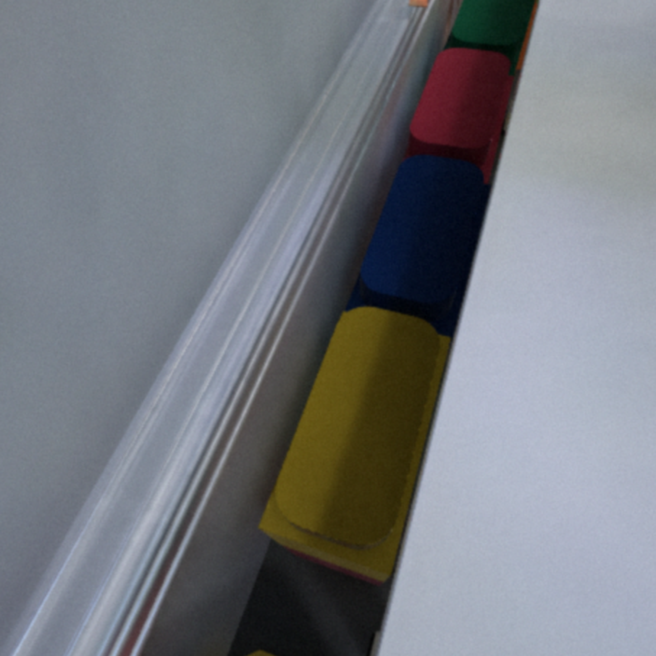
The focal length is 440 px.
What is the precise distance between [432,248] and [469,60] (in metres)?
0.459

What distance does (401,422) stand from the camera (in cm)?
47.2

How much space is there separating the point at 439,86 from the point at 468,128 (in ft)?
0.405

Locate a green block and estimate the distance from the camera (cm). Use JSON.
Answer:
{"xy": [504, 2], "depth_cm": 95.2}

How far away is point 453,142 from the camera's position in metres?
0.725

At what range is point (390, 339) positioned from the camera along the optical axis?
53.2 centimetres

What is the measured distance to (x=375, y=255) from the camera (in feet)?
1.995

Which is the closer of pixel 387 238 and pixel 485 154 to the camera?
pixel 387 238

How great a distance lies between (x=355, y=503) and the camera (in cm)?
42.7

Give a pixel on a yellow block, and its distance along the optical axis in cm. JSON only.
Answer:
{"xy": [368, 414], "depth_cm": 48.0}

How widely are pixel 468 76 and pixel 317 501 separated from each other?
773mm

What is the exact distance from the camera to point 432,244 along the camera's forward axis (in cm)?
61.2

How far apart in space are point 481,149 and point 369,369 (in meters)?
0.434

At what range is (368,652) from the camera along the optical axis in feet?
2.010

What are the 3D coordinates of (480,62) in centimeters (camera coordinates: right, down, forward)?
(28.3, -46.8, 84.1)

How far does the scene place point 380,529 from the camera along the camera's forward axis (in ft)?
1.350

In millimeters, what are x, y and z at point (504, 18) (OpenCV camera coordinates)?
(354, -593, 919)
